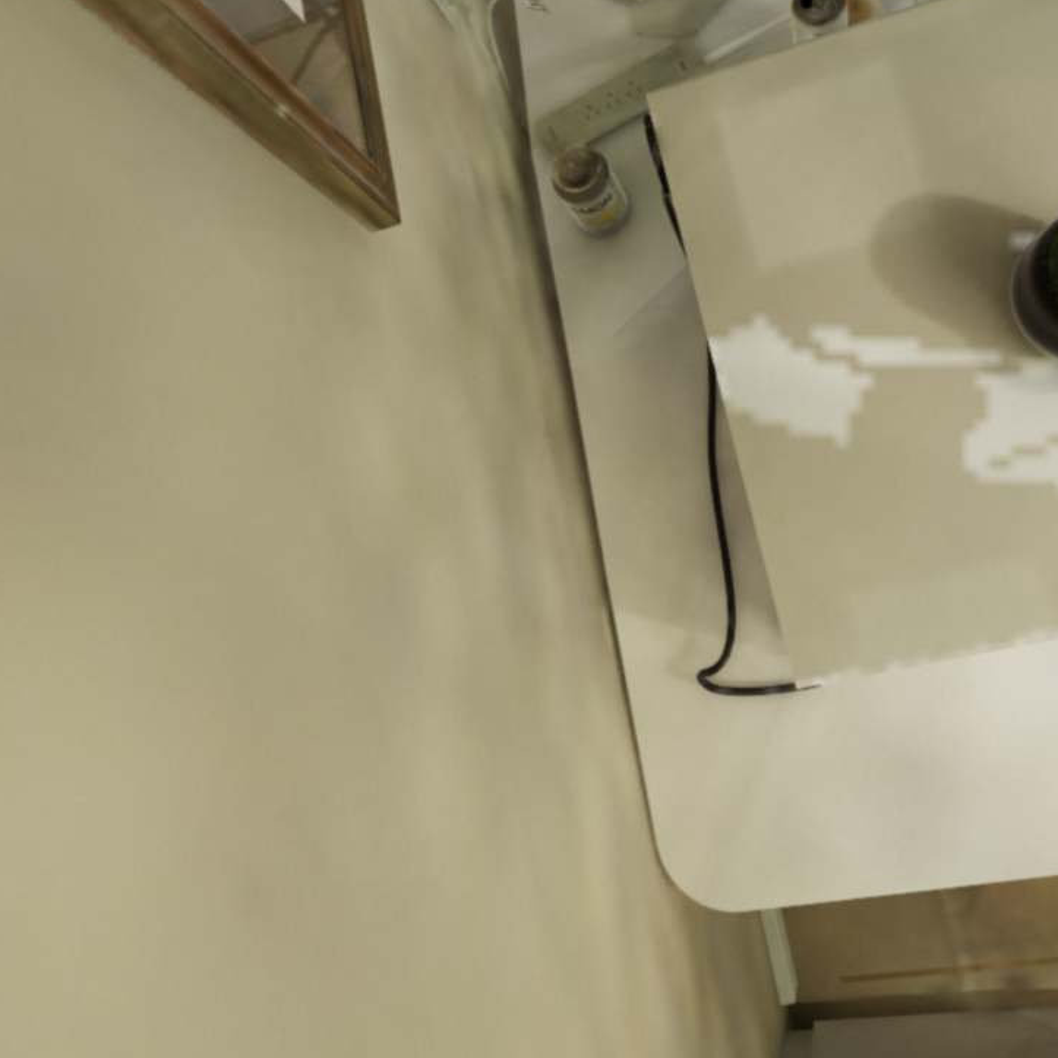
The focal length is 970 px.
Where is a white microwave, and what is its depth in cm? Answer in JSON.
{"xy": [802, 160], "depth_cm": 80.6}
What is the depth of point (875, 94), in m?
0.801
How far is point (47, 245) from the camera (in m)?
0.377
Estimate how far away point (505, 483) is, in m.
0.863
